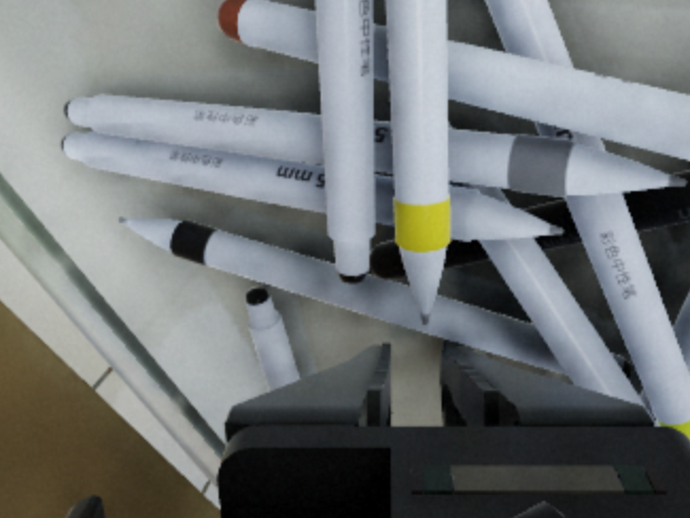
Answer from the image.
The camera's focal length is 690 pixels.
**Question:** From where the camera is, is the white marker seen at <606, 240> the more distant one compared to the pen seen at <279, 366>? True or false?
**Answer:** False.

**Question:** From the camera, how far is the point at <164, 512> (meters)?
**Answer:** 0.208m.

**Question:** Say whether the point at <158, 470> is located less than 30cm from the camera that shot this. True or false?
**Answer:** True.

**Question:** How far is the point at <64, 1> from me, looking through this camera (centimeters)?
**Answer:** 16.3cm.

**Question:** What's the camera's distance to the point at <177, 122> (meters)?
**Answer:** 0.154m.

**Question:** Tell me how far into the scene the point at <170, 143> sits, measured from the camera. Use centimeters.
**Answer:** 16.1cm.

